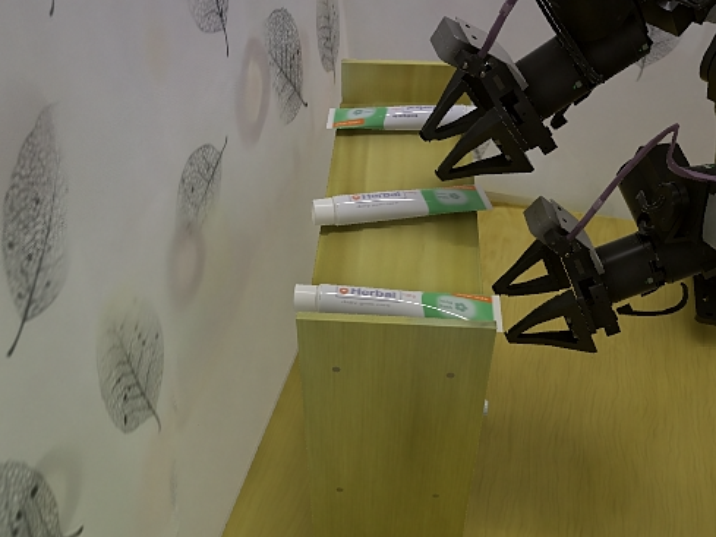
Let me check the distance from the light wooden shelf at (382, 436) to the point at (128, 155). Use inches. -> 12.5 inches.
How far back from the lens is the light wooden shelf at (382, 436)? Use inches. -> 26.8 inches.
what is distance of the point at (400, 515) to the camera
Use inches. -> 30.1 inches.
Say the depth of the point at (680, 215). Use inches. -> 26.5 inches.
camera distance: the point at (603, 56) less than the point at (659, 354)? Return a boolean. -> True
Report the depth value at the point at (489, 166). Use inches. -> 27.7 inches.
What's the depth of the point at (138, 448) in this frame? Use inches. -> 24.9 inches.
